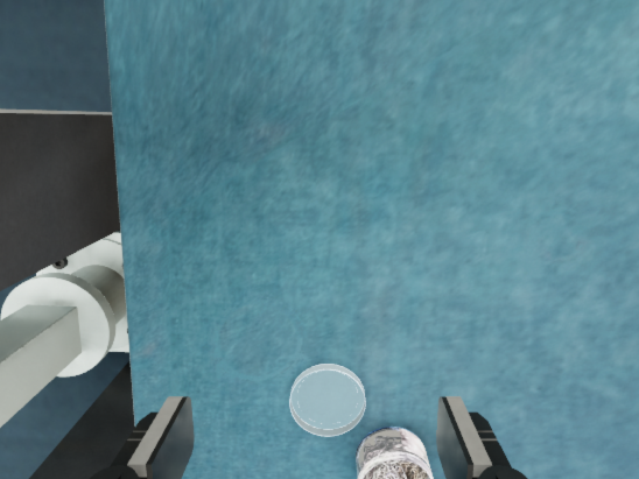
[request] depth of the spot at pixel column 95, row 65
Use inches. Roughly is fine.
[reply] 41
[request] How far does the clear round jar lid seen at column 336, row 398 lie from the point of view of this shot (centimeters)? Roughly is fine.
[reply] 39
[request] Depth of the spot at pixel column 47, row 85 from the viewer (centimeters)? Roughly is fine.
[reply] 106
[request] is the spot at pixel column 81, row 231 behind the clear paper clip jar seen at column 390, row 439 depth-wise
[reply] Yes
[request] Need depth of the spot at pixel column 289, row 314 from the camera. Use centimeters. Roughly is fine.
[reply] 38
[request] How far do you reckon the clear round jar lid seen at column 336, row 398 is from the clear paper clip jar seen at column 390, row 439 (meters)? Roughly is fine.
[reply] 0.05
